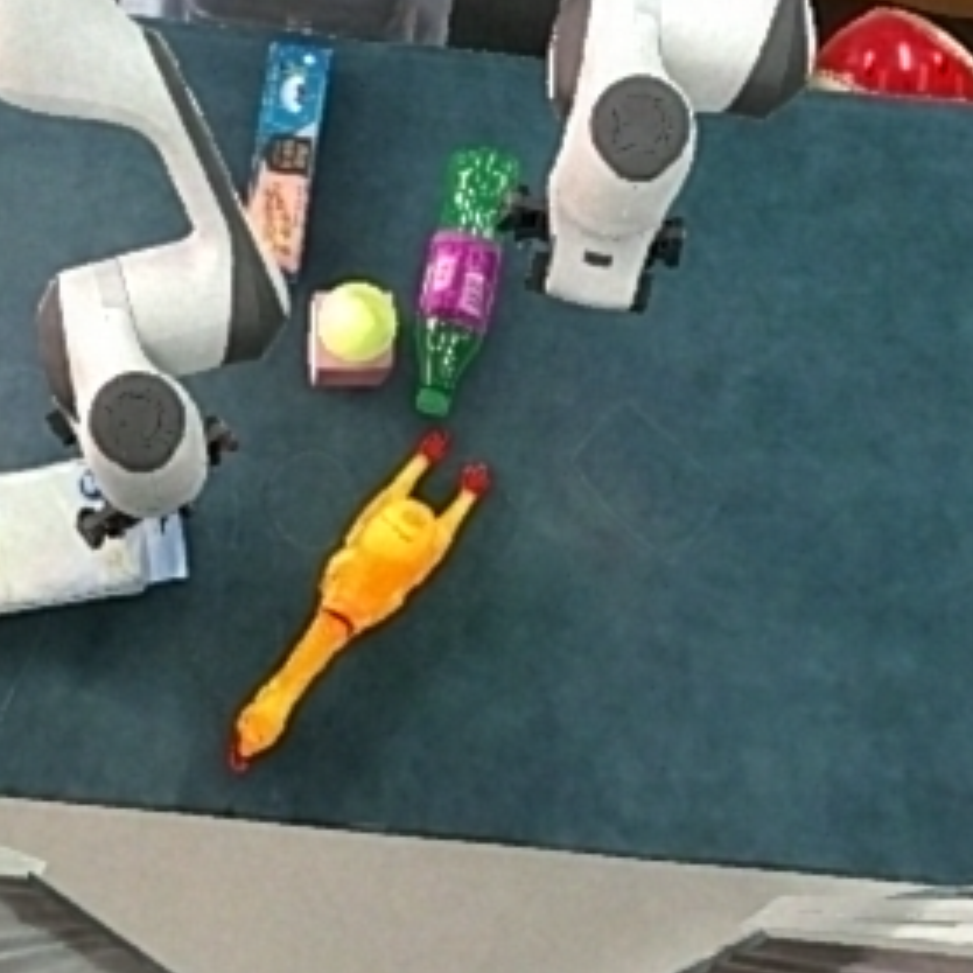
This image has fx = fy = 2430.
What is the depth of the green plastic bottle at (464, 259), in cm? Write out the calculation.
Physical size ≈ 22.5 cm
Opposite edges: (436, 391), (489, 147)
Apparent size = √((489 − 436)² + (391 − 147)²) = 250 px
Distance = focal length × physical size ÷ apparent size = 2430 × 22.5 ÷ 250 = 218.7 cm
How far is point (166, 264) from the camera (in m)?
1.755
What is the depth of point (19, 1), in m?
1.628
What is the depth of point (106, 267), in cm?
176.4
